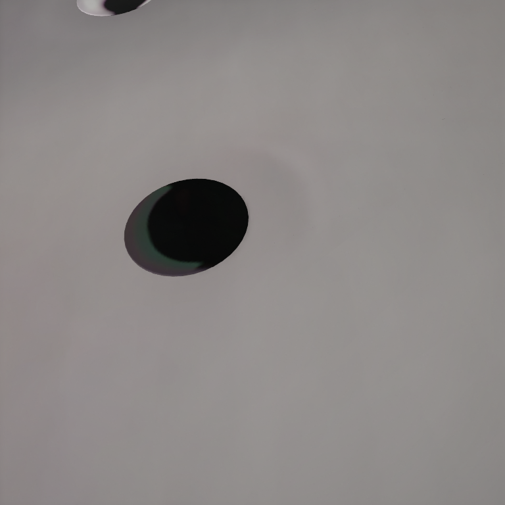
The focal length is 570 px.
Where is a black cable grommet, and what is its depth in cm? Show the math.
Location: (183, 209)
Opposite edges: (125, 247), (246, 207)
Span in the image = sqrt((246 - 125)^2 + (247 - 207)^2) = 127 px
Physical span ≈ 4.8 cm
Depth = focal length * physical span / span in the image = 570 * 4.8 / 127 = 21.5 cm
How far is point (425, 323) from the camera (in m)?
0.18
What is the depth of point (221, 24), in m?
0.30
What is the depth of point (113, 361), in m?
0.19
